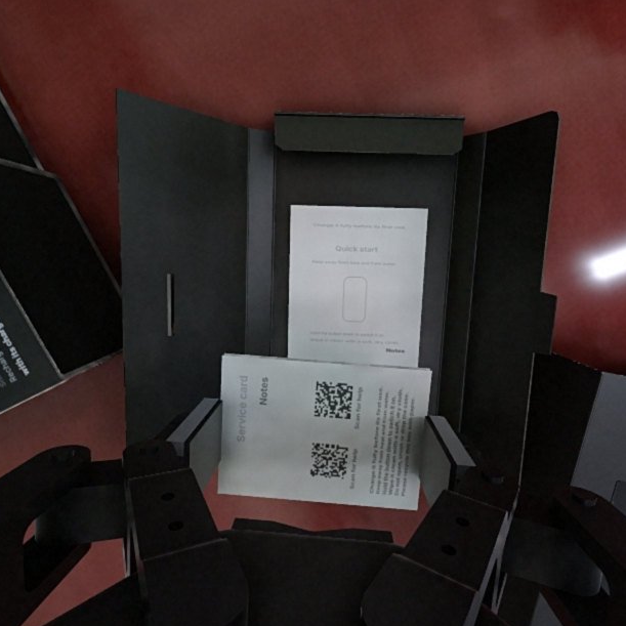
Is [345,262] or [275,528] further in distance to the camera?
[345,262]

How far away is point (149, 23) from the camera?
210 mm

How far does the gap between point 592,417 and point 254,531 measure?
0.532 ft

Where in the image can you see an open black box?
(483, 278)

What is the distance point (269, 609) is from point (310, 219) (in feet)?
0.591

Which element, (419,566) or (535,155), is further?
(535,155)

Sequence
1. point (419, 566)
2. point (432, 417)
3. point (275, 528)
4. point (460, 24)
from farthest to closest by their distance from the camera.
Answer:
point (460, 24)
point (432, 417)
point (275, 528)
point (419, 566)

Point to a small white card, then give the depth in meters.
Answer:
(340, 426), 0.143 meters

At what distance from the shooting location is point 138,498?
0.252 feet

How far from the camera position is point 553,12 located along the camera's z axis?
0.200m

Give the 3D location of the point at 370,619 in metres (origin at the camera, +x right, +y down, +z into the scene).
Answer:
(0.007, 0.037, 0.051)

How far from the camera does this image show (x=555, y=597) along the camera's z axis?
92 millimetres

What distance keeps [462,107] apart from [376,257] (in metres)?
0.086

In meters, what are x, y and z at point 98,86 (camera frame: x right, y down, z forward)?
(-0.110, -0.117, 0.216)

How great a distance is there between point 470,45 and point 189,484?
0.752 ft

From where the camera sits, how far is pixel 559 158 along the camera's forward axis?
20.9 centimetres

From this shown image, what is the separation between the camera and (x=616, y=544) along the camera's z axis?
3.12 inches

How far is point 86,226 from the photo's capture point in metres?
0.227

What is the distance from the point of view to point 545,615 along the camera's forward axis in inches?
7.50
